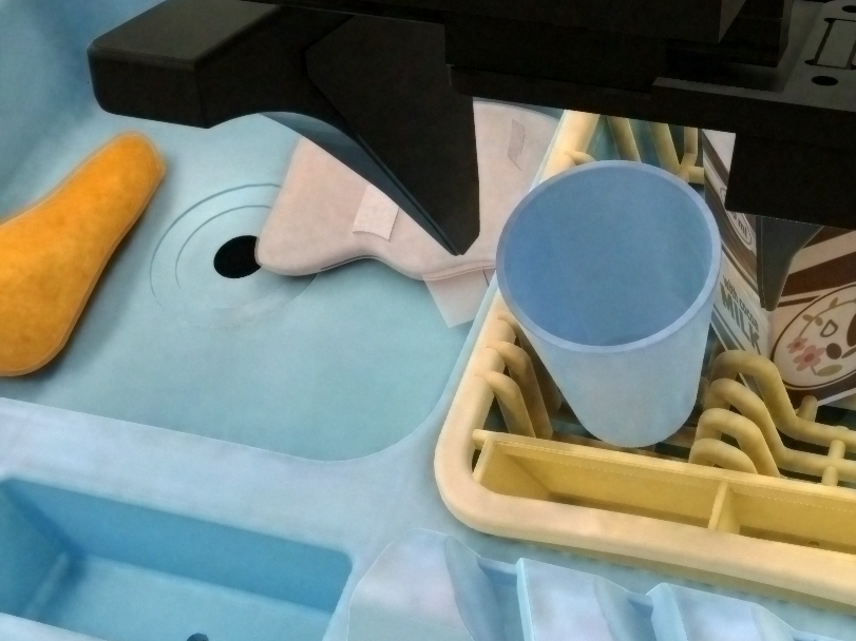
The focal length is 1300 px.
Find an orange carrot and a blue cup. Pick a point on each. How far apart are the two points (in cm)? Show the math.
Orange carrot: pixel (64, 273), depth ≈ 39.0 cm
Blue cup: pixel (607, 294), depth ≈ 32.6 cm
Gap in the image plane ≈ 16.0 cm
Depth gap = 39.0 − 32.6 = 6.4 cm
Distance = √(gap in the image plane² + depth gap²) = √(16.0² + 6.4²) = 17.2 cm
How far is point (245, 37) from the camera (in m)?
0.199
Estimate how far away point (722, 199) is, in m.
0.314
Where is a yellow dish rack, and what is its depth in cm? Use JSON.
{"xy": [729, 542], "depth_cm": 26.8}
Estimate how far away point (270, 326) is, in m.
0.401
